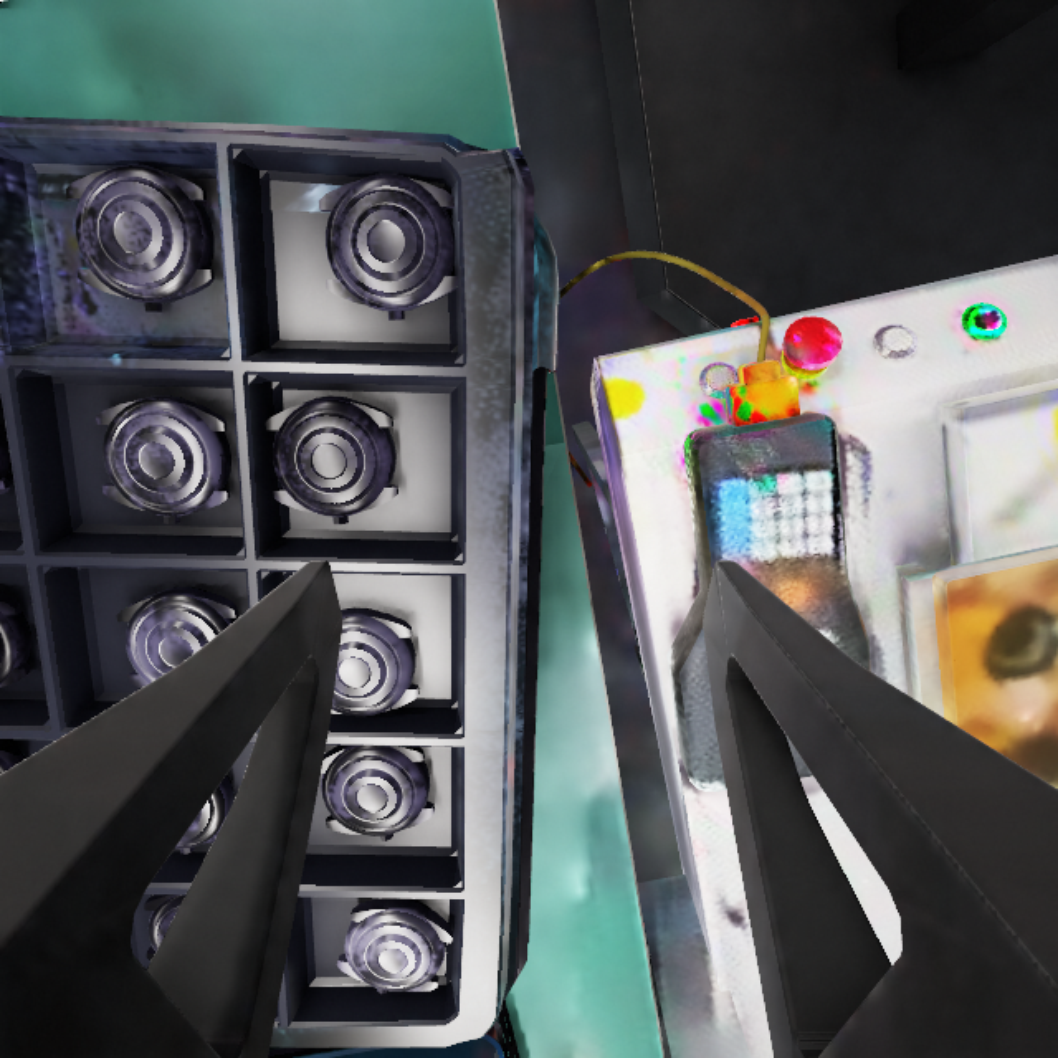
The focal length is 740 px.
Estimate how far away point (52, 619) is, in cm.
24.9
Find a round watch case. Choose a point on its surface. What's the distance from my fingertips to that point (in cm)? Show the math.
Where the fingertips would meet: pixel (522, 590), depth ~ 11.8 cm
Round watch case: pixel (397, 214), depth ~ 22.1 cm
Forward = object depth - fingertip depth = 22.1 - 11.8 = 10.3 cm
Right of the fingertips ~ -3.8 cm
Down from the fingertips ~ -10.3 cm
Total distance = sqrt(forward**2 + right**2 + down**2) = sqrt(10.3**2 + (-3.8)**2 + (-10.3)**2) = 15.1 cm
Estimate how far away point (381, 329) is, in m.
0.241
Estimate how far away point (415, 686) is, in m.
0.266
